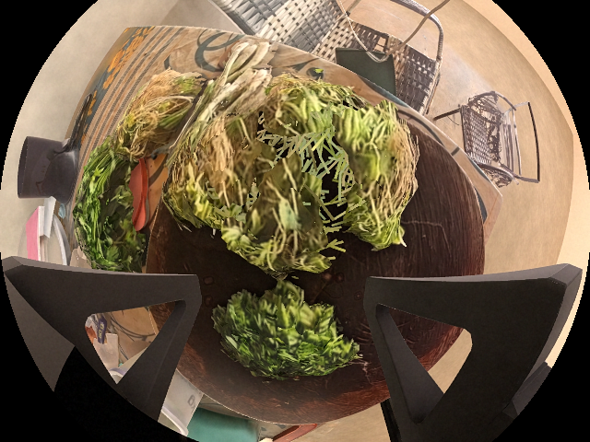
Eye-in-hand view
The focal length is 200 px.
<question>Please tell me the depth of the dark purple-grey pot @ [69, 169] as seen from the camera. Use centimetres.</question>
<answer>22.0</answer>
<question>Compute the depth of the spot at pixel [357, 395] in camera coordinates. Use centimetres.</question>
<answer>17.0</answer>
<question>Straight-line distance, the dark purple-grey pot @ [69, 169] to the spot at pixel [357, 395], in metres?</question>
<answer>0.616</answer>
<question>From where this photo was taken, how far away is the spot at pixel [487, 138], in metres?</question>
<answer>0.706</answer>
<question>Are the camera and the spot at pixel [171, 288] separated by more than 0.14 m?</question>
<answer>Nope.</answer>
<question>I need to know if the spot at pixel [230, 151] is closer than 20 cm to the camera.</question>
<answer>Yep.</answer>
